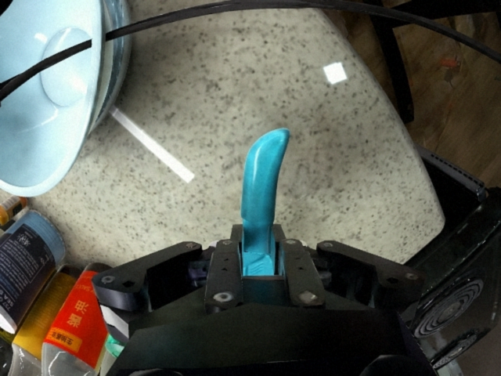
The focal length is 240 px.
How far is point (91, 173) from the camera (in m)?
0.206
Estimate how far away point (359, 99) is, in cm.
18.3
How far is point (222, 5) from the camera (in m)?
0.099
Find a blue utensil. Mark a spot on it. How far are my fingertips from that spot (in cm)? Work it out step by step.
Where the fingertips would meet: at (256, 237), depth ≈ 16.6 cm
Blue utensil: at (261, 171), depth ≈ 13.3 cm
Ahead = object depth - fingertip depth = 13.3 - 16.6 = -3.3 cm
Right of the fingertips ≈ 0.1 cm
Down from the fingertips ≈ -4.4 cm
Distance = sqrt(ahead^2 + right^2 + down^2) = sqrt((-3.3)^2 + 0.1^2 + (-4.4)^2) = 5.5 cm
